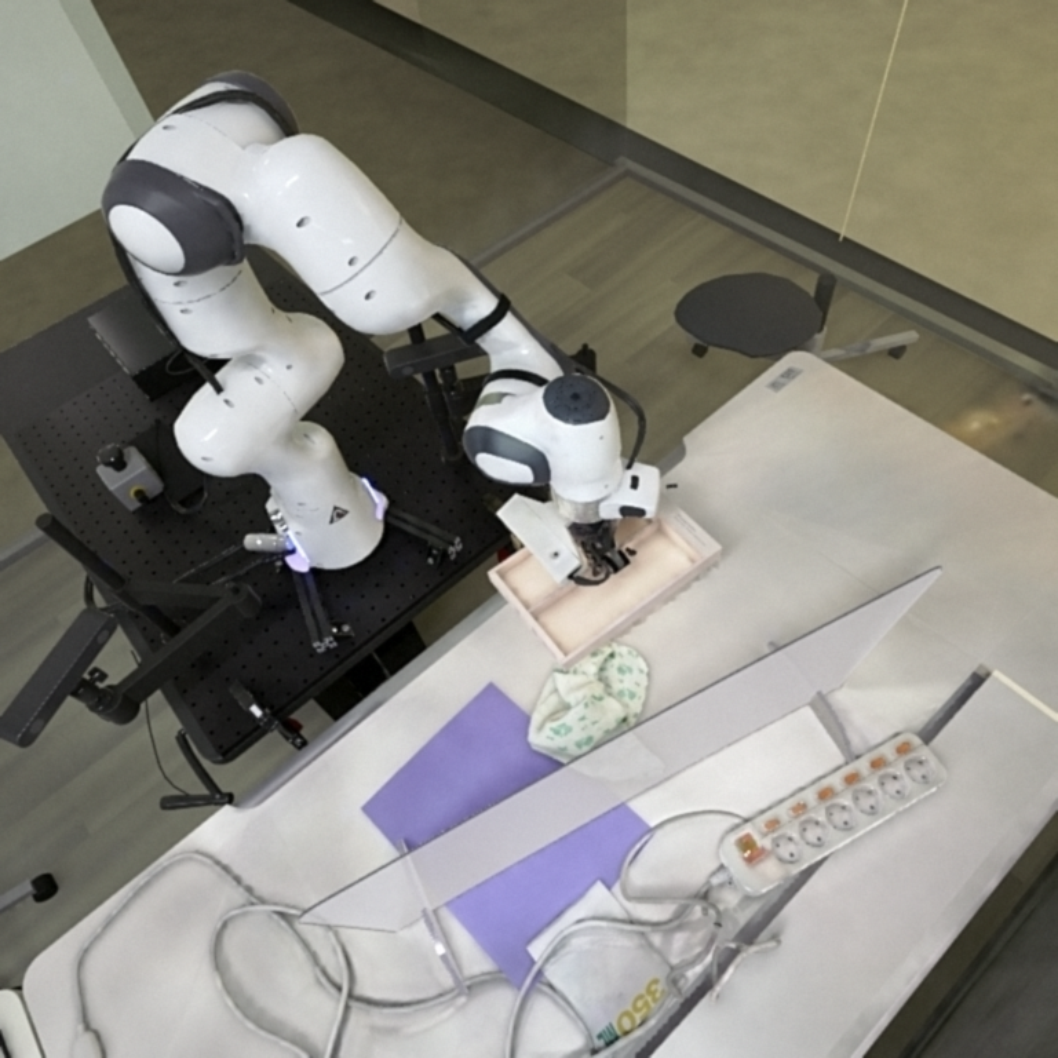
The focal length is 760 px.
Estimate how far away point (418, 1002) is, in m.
0.947
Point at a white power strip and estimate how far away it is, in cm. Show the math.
Position in the image: (891, 790)
Edge pixels: (712, 883), (931, 752)
Size in pixels = sqrt((931 - 712)**2 + (883 - 752)**2) = 255 px
Actual size ~ 33.8 cm
Distance = focal length * actual size / size in pixels = 760 * 33.8 / 255 = 100.7 cm
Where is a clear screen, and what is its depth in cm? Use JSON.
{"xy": [755, 704], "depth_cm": 91.8}
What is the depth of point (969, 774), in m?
1.018
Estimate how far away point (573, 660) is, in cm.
100.8
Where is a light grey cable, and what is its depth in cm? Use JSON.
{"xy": [88, 1044], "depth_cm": 94.8}
